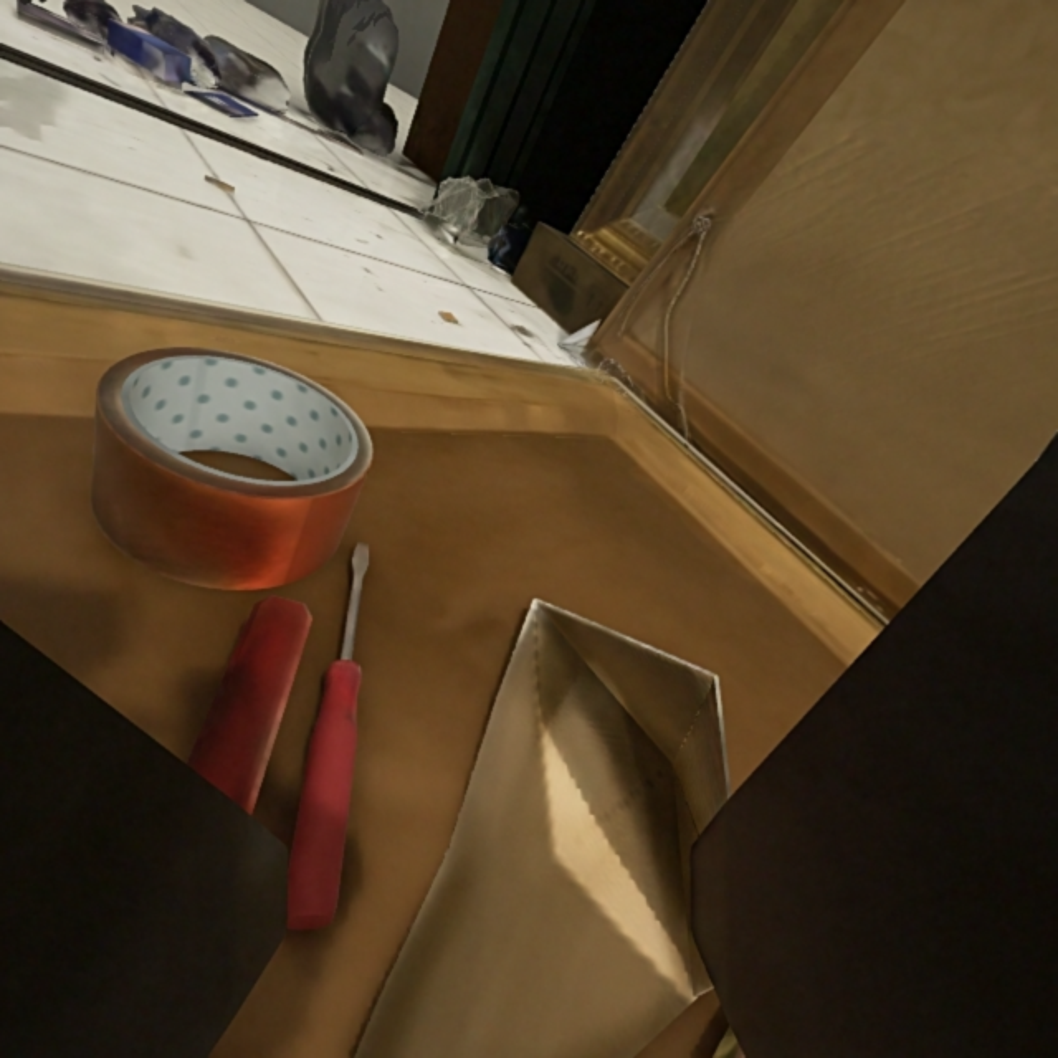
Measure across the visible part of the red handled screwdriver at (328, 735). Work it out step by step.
Actual span ≈ 1.5 cm
Edges: (312, 734), (356, 739)
Span in pixels = √((356 - 312)² + (739 - 734)²) = 44 px
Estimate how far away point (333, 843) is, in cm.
15.9
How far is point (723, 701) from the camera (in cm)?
32.1
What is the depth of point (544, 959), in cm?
17.3
